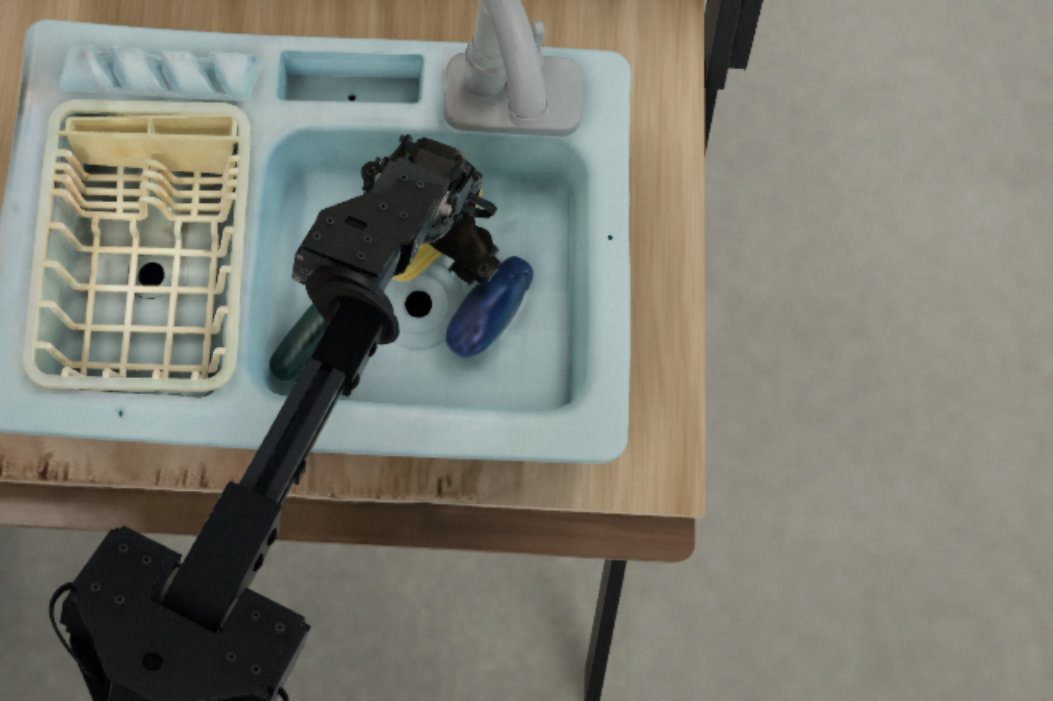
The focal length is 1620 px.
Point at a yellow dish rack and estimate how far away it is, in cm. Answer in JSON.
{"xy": [199, 132], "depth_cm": 105.2}
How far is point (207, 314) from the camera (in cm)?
104.2
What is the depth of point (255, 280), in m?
1.011
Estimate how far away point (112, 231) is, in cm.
106.6
